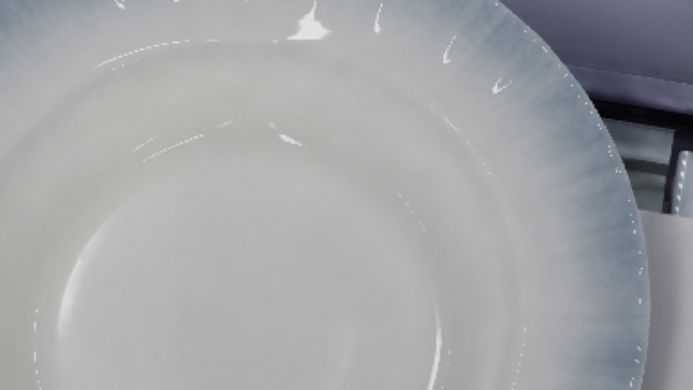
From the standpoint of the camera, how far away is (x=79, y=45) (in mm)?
720

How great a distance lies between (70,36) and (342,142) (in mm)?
79

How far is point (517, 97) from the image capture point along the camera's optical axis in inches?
27.92

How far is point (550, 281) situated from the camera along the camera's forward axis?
2.277ft

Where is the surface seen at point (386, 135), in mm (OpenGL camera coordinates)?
(11, 16, -730)

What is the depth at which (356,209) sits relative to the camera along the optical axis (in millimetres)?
733

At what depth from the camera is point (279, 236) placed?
73.2 centimetres

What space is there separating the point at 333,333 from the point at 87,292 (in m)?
0.067

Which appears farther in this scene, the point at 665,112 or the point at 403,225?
the point at 665,112

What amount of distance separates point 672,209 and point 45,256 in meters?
0.173

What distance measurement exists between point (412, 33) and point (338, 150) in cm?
4.1

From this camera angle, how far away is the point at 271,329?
0.723 m

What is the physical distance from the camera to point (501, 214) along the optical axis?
0.704m

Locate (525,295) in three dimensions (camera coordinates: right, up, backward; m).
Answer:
(0.045, -0.026, -0.695)

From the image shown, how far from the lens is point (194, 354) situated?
2.366 ft

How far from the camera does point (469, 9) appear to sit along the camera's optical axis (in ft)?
2.345

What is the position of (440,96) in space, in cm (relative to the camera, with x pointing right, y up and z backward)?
(2.5, 2.6, -71.4)

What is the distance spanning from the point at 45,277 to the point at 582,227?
145 mm

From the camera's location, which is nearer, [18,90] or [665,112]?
[18,90]

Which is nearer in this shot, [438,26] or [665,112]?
[438,26]
